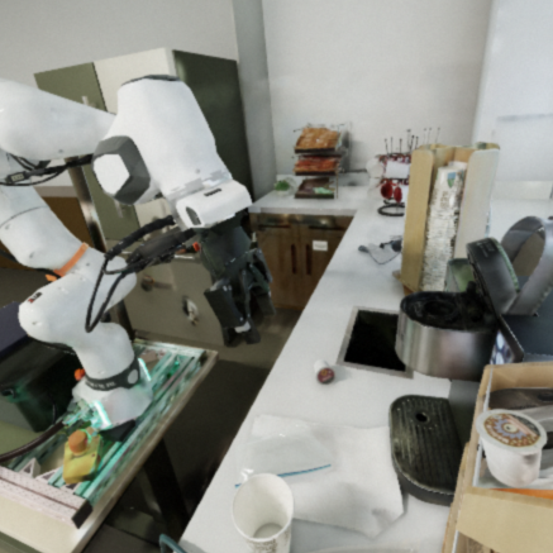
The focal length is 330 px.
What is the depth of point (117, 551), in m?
1.150
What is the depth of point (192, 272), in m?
2.065
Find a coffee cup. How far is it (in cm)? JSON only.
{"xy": [270, 495], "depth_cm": 51.7}
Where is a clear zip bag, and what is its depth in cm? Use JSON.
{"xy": [306, 453], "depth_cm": 61.3}
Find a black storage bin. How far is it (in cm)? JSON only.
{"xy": [34, 358], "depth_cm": 85.6}
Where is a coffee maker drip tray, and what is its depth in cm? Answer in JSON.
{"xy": [413, 424], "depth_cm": 63.5}
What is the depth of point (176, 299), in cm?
222.6
